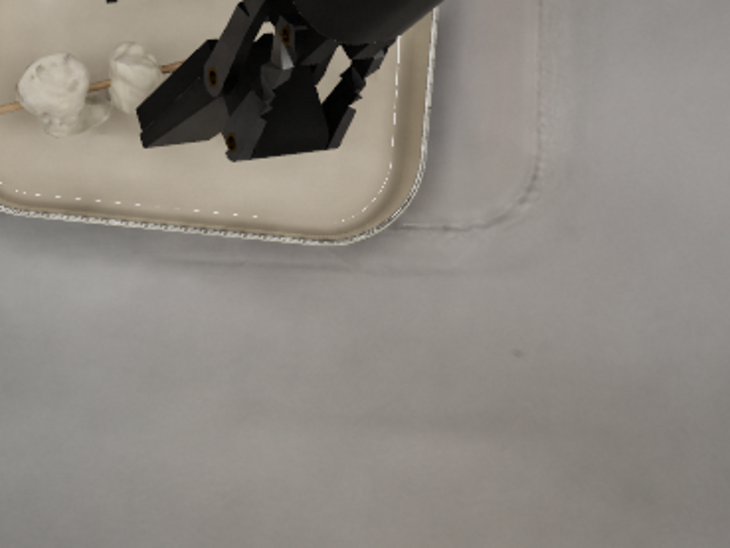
**Find the distance between the spot at pixel x=181, y=378 and the camera. Measure in cm.**
107.5

**i need the depth for the spot at pixel x=489, y=266
Measure in cm.**
109.1

**Please tell me the depth of the spot at pixel x=62, y=471 as seen from the camera. Measure in cm.**
106.5

**What's the camera's distance to the spot at pixel x=335, y=274 (cm)?**
108.7

**The spot at pixel x=404, y=54 is how far from the camera (cm)?**
110.3

**please estimate depth for the spot at pixel x=634, y=179
Measure in cm.**
110.2

**How far from the camera would you say the spot at pixel x=321, y=531 is (cm)?**
106.6

